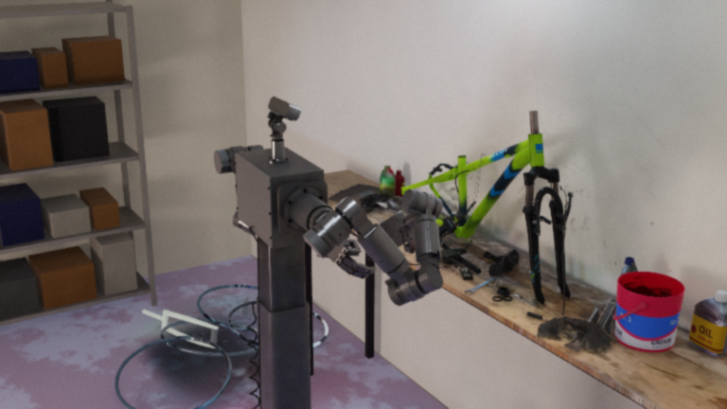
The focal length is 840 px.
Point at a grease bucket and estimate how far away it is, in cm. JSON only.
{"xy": [638, 298], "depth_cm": 255.6}
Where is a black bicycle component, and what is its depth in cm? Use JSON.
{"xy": [455, 257], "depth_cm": 323.4}
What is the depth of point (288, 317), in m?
2.72
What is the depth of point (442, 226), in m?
3.41
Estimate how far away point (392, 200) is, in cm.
394.3
